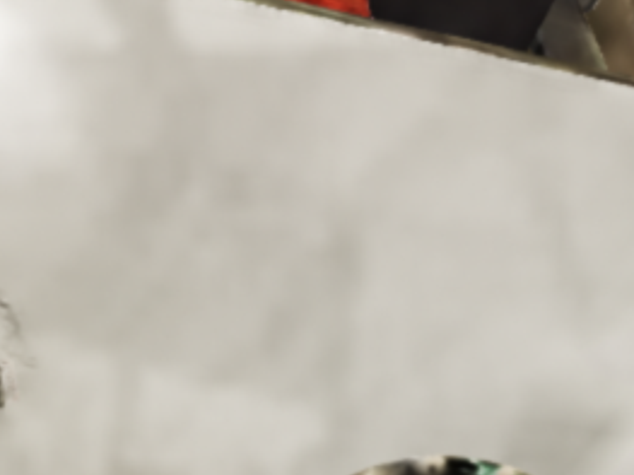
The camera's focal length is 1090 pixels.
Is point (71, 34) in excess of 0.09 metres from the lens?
yes

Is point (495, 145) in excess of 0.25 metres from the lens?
no

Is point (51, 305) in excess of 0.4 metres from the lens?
no

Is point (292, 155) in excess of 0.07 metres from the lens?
yes

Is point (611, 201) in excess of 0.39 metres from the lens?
no

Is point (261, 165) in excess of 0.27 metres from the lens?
no

